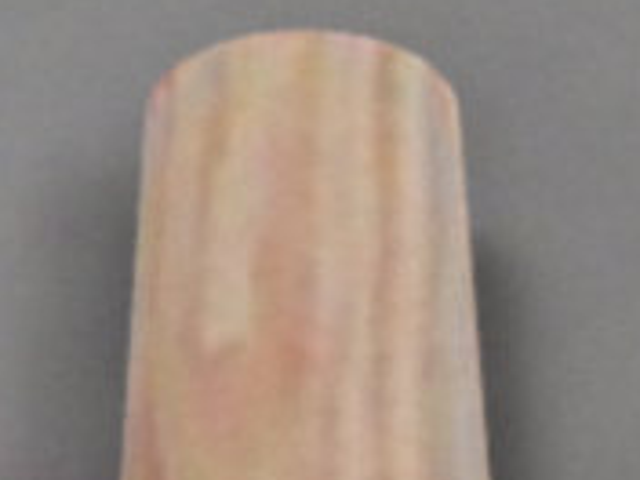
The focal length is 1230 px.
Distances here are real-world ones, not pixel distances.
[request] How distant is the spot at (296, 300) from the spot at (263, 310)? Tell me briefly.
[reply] Approximately 0.4 centimeters.
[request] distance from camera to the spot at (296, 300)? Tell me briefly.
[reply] Somewhere near 14.0 centimeters.
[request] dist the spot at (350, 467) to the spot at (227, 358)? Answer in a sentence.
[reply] It comes to 1.9 centimeters.
